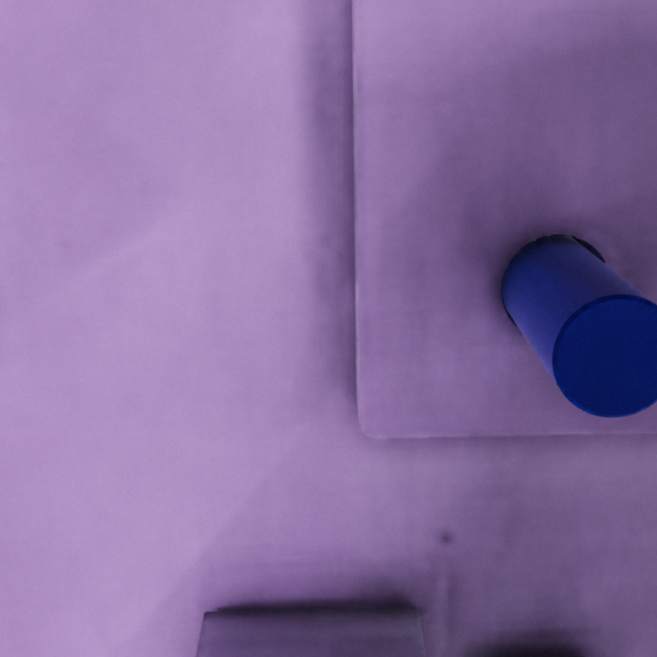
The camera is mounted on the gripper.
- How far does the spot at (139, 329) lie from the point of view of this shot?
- ~17.4cm.
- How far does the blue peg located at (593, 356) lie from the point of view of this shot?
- ~12.4cm.
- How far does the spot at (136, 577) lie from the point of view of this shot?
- ~18.7cm.
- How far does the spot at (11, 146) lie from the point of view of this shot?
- ~16.5cm.
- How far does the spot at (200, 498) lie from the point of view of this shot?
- ~18.3cm.
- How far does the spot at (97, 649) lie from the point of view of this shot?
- ~19.1cm.
